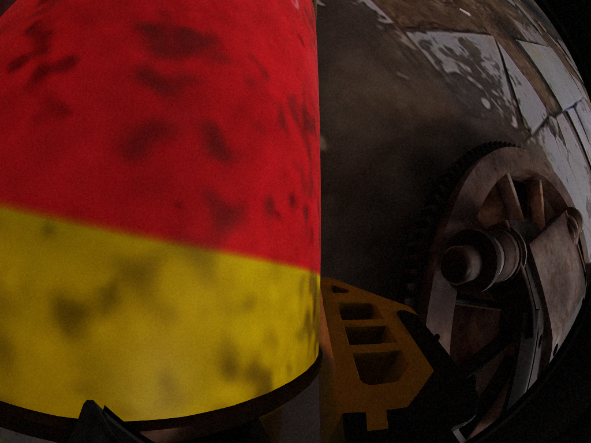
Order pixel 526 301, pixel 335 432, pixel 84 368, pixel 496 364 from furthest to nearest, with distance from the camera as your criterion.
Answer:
pixel 496 364
pixel 526 301
pixel 335 432
pixel 84 368

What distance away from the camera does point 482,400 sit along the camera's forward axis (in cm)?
14.0

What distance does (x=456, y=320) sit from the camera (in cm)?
15.4

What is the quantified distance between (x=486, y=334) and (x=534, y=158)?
0.17 m

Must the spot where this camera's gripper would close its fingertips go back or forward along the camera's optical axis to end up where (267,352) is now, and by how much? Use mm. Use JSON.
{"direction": "back", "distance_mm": 62}

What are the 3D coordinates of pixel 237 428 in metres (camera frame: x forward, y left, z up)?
(0.030, 0.009, -0.031)

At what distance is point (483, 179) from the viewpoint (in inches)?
6.13

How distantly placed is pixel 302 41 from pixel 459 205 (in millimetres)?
140

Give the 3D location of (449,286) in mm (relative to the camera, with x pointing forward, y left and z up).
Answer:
(135, -93, -39)

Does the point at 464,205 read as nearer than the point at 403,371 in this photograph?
No

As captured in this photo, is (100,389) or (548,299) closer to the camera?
(100,389)

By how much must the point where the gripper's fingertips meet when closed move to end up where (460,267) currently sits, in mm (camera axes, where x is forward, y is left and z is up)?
(7, -73, 4)

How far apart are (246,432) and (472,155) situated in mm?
222

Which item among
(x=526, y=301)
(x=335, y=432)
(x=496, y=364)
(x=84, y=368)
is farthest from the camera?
(x=496, y=364)

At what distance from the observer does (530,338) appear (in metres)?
0.10

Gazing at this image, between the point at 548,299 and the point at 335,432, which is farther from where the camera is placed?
the point at 548,299

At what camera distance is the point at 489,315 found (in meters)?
0.16

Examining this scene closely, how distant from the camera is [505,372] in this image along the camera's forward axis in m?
0.14

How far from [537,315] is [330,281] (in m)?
0.14

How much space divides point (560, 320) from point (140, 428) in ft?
0.76

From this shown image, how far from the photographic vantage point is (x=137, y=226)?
0.95 inches

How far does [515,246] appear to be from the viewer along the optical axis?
11.6cm

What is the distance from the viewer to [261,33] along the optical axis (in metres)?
0.04

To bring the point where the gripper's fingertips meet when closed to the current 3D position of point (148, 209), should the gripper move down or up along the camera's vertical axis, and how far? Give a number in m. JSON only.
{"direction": "up", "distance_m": 0.027}

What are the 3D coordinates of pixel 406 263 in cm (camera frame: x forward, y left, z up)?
(15.8, -7.2, -2.7)

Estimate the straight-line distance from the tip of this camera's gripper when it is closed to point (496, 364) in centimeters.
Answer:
20.0

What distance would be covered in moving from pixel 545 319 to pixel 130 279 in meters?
0.22
